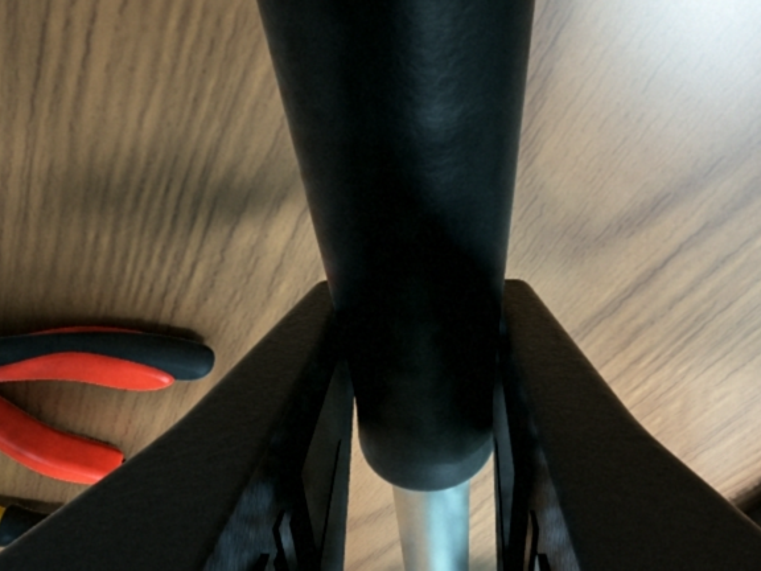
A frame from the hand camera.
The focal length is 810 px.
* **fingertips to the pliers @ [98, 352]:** 18.3 cm
